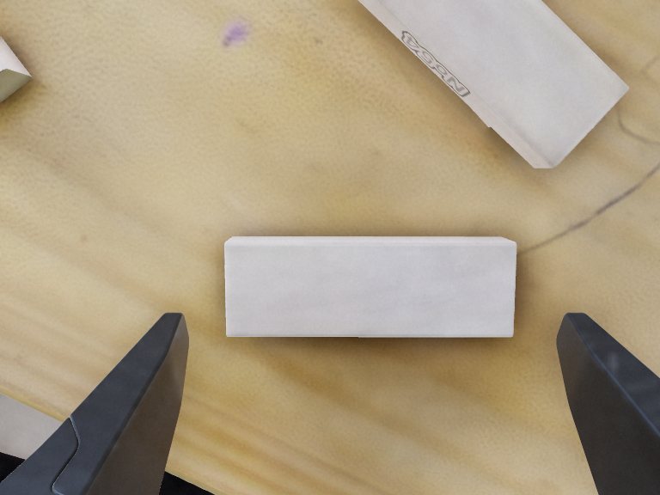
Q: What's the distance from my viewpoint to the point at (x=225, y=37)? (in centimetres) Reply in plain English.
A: Somewhere near 16.1cm.
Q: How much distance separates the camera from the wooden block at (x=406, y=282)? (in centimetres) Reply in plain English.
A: Estimated at 15.5cm.
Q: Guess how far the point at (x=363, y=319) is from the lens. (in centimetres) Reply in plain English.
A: It's about 15.6cm away.
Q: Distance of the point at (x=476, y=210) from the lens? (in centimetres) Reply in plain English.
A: About 16.7cm.
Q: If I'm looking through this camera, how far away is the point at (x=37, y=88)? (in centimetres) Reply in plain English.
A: About 16.2cm from the camera.
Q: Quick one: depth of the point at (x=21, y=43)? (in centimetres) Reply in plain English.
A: Approximately 16.1cm.
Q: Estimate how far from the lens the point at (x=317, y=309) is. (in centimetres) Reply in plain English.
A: It's roughly 15.6cm from the lens.
